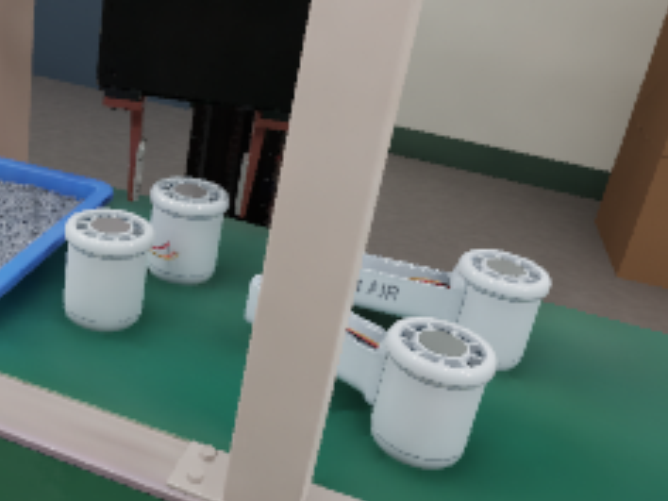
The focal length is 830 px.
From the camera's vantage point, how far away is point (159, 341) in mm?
515

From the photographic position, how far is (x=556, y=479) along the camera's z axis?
1.580ft

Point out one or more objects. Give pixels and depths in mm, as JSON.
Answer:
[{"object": "white cylinder", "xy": [174, 202], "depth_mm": 558}]

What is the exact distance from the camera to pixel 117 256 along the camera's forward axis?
0.484m

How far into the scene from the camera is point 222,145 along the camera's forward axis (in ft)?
4.145

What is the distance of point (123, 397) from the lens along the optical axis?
17.90 inches

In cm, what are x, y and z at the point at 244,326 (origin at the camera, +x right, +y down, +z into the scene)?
(-6.2, 5.1, 55.4)

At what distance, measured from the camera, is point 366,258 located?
58.6cm

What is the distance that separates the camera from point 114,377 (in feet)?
1.539

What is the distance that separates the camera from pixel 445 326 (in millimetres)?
477

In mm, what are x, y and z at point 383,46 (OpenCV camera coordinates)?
(15, -73, 303)
